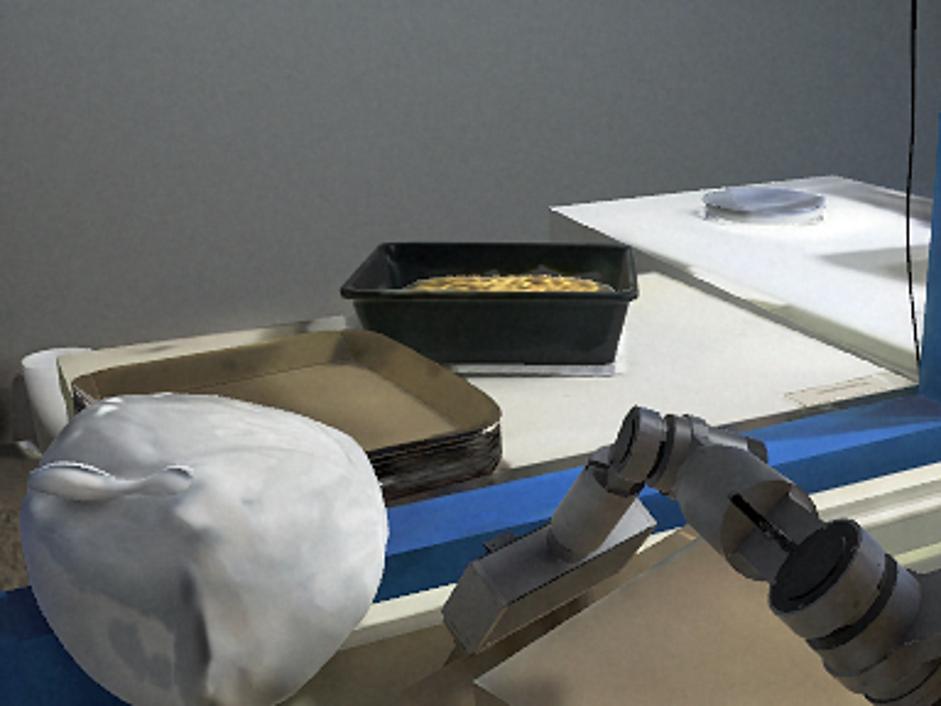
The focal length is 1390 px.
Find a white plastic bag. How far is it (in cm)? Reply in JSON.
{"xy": [143, 511], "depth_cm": 104.9}
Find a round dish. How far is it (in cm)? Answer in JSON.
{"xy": [780, 202], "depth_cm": 287.6}
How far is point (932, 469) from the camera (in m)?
1.562
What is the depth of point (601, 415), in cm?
165.6
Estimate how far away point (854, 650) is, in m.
0.687
